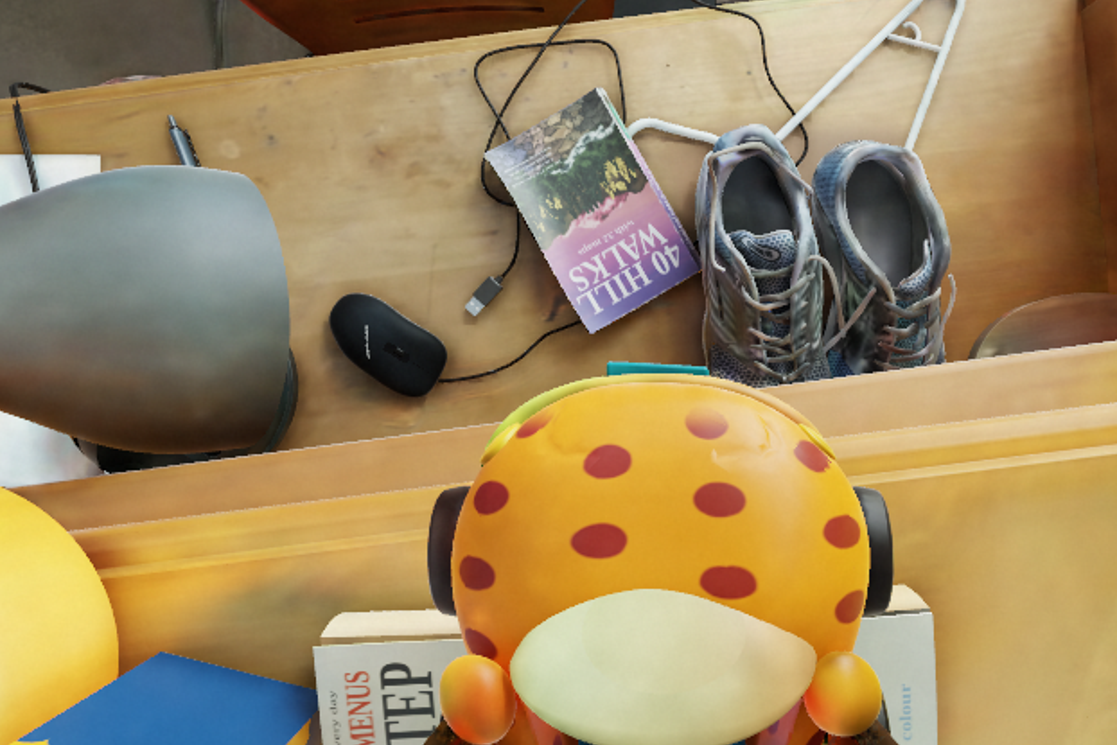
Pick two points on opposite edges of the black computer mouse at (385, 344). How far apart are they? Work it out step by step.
Actual size ≈ 10.1 cm
Edge pixels: (332, 309), (437, 379)
Size in pixels = √((437 − 332)² + (379 − 309)²) = 126 px
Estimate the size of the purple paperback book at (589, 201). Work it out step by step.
Actual size ≈ 16.8 cm
Edge pixels: (542, 120), (648, 301)
Size in pixels = √((648 − 542)² + (301 − 120)²) = 210 px
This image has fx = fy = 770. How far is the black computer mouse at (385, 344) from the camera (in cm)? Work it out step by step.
Depth = focal length × actual size ÷ size in pixels = 770 × 10.1 ÷ 126 = 61.7 cm
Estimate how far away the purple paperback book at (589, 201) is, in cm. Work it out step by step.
Depth = focal length × actual size ÷ size in pixels = 770 × 16.8 ÷ 210 = 61.6 cm
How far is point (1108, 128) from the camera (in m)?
0.63
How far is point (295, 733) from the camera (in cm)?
21.7
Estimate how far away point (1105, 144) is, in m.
0.64
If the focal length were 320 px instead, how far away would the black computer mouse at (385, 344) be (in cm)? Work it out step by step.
Depth = focal length × actual size ÷ size in pixels = 320 × 10.1 ÷ 126 = 25.7 cm
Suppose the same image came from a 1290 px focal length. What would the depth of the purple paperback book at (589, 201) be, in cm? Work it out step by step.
Depth = focal length × actual size ÷ size in pixels = 1290 × 16.8 ÷ 210 = 103.2 cm
